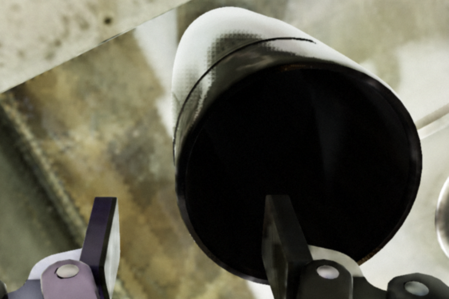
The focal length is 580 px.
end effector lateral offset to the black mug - Right 6.6 cm
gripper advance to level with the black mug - 8.6 cm
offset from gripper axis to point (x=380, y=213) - Right 7.3 cm, down 1.6 cm
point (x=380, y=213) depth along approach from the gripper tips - 3.3 cm
